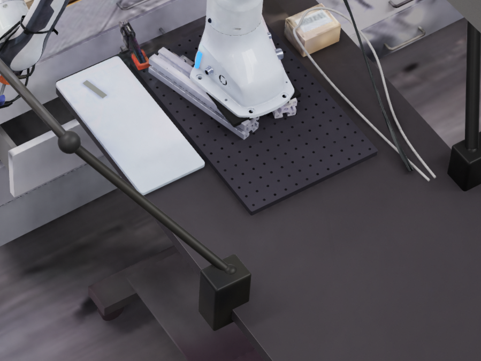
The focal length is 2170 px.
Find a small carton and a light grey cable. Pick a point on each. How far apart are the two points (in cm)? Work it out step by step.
Small carton: pixel (318, 32), depth ≈ 447.7 cm
Light grey cable: pixel (306, 52), depth ≈ 444.8 cm
Offset across the image ≈ 4.9 cm
Depth offset = 447.7 − 444.8 = 2.9 cm
Total distance = √(offset across the image² + depth offset²) = √(4.9² + 2.9²) = 5.7 cm
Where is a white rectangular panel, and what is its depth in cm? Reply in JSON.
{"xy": [129, 116], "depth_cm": 436.3}
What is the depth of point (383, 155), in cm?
434.1
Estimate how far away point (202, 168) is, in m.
4.30
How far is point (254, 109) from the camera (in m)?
4.31
